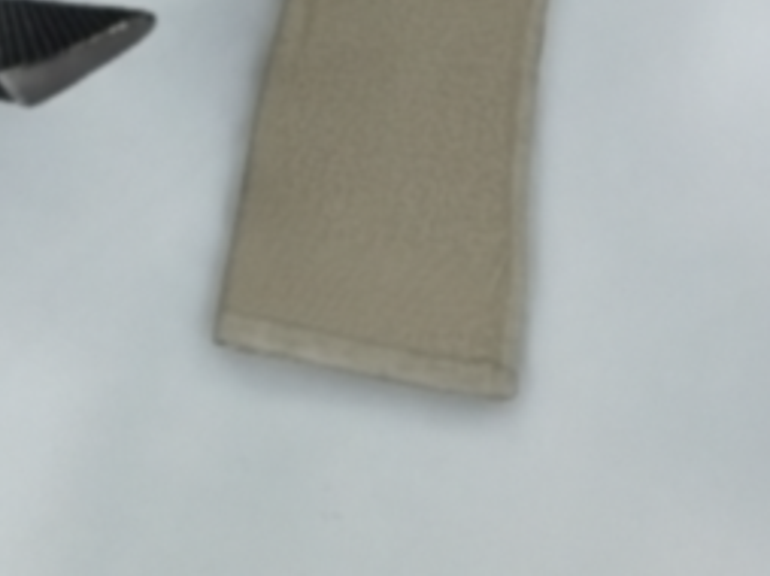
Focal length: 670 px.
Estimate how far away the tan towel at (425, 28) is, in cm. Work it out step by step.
True size ≈ 16.2 cm
Edges: (282, 10), (542, 43)
Size in pixels = √((542 - 282)² + (43 - 10)²) = 262 px
Depth = focal length × true size / size in pixels = 670 × 16.2 / 262 = 41.4 cm
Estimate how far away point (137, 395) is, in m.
0.373
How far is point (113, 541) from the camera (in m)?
0.352
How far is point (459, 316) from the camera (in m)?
0.370
